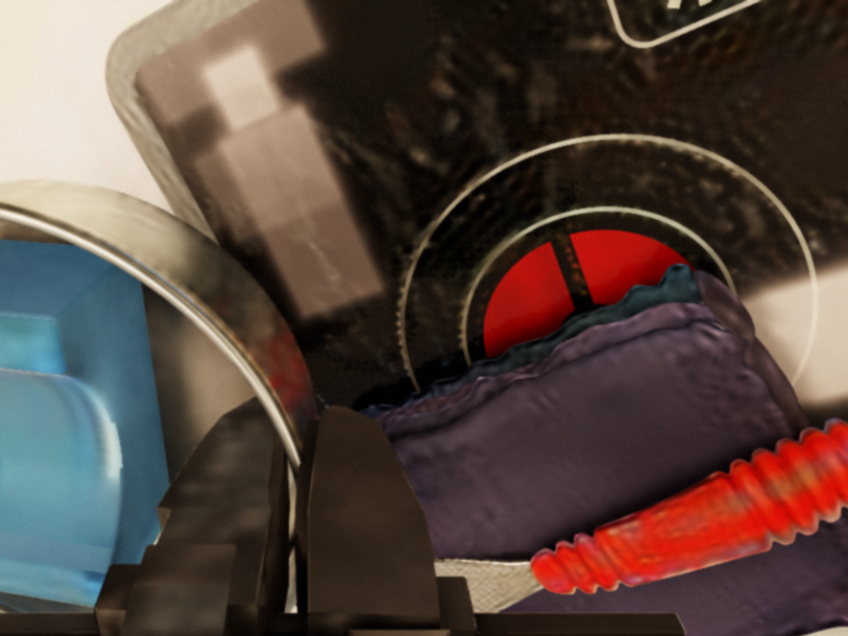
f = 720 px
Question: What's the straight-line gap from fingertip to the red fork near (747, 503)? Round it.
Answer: 0.10 m.

